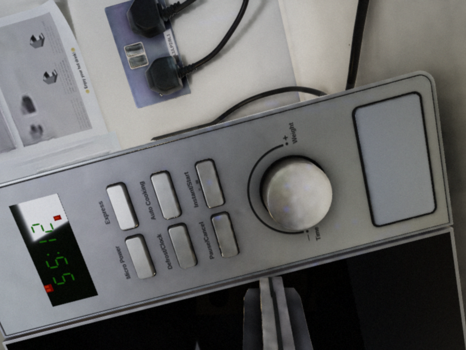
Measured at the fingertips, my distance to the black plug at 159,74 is 0.355 m.
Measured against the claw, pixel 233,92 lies left.
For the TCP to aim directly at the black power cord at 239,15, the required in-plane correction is 0.018 m to the left and 0.151 m up.
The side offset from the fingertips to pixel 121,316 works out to 0.076 m to the left.
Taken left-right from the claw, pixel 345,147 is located 0.036 m to the right.
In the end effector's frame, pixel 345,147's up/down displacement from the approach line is 0.063 m up.
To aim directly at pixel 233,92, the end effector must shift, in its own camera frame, up.
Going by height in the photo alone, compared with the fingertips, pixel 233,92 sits higher.
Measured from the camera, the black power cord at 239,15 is 0.380 m away.
